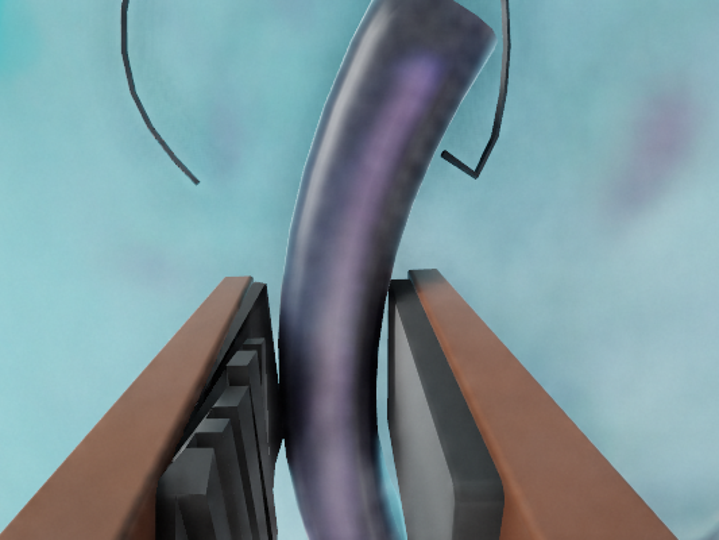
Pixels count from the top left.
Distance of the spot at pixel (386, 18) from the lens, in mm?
~44 mm.
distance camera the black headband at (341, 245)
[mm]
~48 mm.
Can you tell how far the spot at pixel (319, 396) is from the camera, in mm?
~52 mm.
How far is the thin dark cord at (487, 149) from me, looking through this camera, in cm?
~5.8 cm.
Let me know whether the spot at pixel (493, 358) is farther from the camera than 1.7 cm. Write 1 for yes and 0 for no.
1
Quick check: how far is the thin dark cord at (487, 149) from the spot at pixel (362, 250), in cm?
~2.4 cm.
